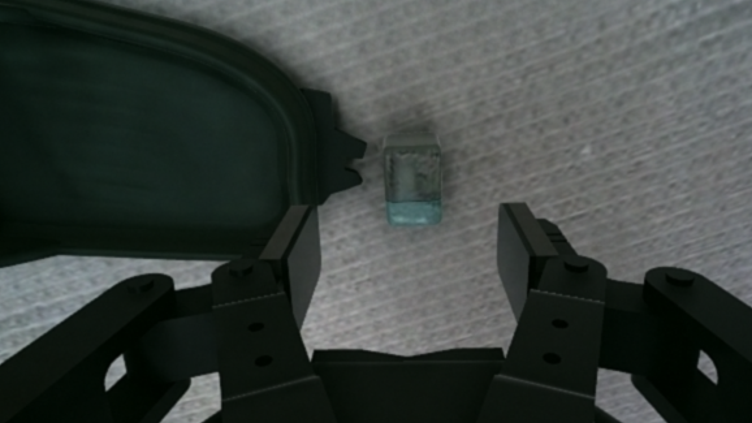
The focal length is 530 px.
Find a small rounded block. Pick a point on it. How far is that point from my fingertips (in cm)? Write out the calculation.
Where the fingertips would meet: at (408, 239), depth ≈ 15.2 cm
Small rounded block: at (400, 216), depth ≈ 21.9 cm
Ahead = object depth - fingertip depth = 21.9 - 15.2 = 6.7 cm
Right of the fingertips ≈ -0.2 cm
Down from the fingertips ≈ -0.3 cm
Distance = sqrt(ahead^2 + right^2 + down^2) = sqrt(6.7^2 + (-0.2)^2 + (-0.3)^2) = 6.7 cm
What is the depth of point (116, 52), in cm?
20.2
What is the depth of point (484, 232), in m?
0.248
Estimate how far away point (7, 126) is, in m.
0.214
